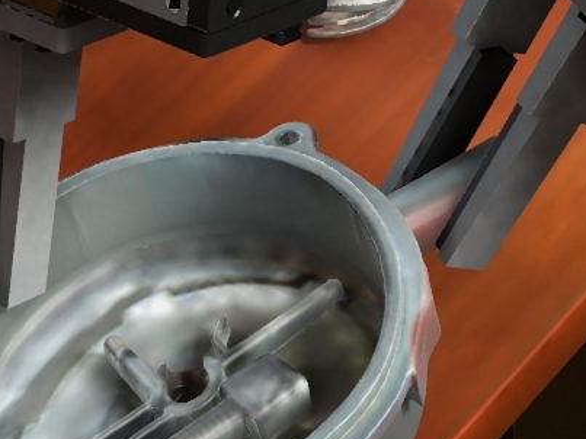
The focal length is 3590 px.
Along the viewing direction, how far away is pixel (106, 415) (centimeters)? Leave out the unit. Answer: 86.4
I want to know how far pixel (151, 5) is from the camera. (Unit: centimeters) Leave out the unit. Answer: 78.5
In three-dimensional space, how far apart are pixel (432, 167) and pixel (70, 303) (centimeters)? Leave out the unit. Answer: 9.6
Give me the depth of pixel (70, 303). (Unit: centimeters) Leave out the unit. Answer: 89.1
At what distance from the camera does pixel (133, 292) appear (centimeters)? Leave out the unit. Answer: 88.8
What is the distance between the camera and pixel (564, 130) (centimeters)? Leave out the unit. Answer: 85.3
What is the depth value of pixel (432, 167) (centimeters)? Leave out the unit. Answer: 88.0
